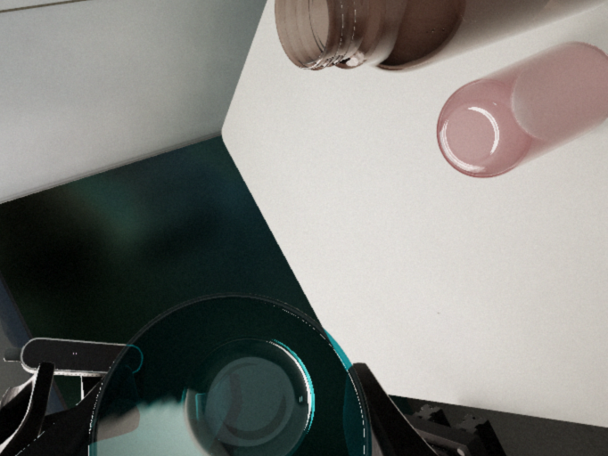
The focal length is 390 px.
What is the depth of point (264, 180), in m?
0.739
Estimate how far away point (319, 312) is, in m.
0.775
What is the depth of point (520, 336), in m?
0.400
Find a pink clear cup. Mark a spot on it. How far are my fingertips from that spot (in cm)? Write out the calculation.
Where the fingertips would meet: at (240, 386), depth ≈ 12.8 cm
Pink clear cup: at (518, 116), depth ≈ 22.1 cm
Ahead = object depth − fingertip depth = 22.1 − 12.8 = 9.3 cm
Right of the fingertips ≈ 15.2 cm
Down from the fingertips ≈ -12.3 cm
Straight-line distance = √(ahead² + right² + down²) = √(9.3² + 15.2² + (-12.3)²) = 21.7 cm
